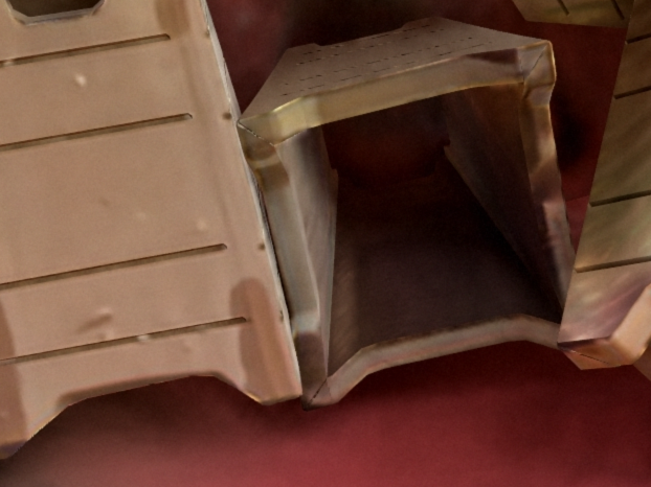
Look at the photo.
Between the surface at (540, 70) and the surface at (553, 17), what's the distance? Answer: 6.1 centimetres
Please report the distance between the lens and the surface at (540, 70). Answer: 29.4 centimetres
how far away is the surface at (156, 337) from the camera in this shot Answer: 29.9 centimetres
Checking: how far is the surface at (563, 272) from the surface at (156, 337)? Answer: 10.7 centimetres
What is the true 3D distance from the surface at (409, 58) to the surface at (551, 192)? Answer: 5.0 centimetres
